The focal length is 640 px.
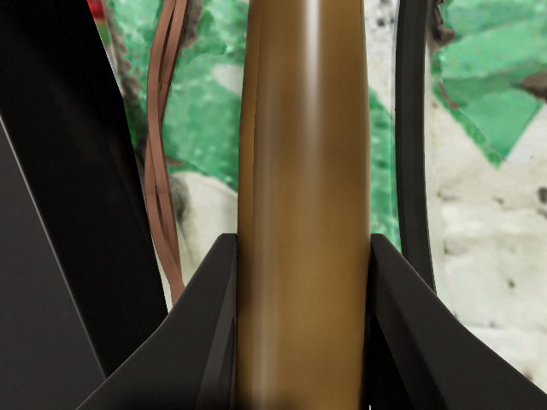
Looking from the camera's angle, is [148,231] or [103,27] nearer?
[103,27]

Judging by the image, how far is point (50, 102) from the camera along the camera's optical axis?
424mm

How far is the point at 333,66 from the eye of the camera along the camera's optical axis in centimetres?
10.2

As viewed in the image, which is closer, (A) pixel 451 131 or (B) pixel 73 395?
(A) pixel 451 131

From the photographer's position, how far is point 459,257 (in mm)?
223

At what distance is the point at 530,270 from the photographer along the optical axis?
0.731 feet

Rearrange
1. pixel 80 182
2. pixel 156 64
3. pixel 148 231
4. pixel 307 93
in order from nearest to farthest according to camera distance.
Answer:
pixel 307 93 → pixel 156 64 → pixel 80 182 → pixel 148 231

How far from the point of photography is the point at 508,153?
0.221 m

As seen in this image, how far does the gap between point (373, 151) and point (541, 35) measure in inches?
2.73

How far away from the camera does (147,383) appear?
7.3 centimetres

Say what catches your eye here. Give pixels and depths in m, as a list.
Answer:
- brown twisted wire (166,46): 0.212 m
- black cable (415,77): 0.209 m

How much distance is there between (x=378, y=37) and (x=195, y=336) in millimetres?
161

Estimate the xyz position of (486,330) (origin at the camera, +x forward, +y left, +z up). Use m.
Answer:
(0.224, -0.074, -0.044)

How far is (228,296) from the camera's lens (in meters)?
0.098

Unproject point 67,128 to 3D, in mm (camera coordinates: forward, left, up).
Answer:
(439, 141, 52)

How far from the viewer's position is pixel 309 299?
10.2cm

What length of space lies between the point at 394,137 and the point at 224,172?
2.35 inches
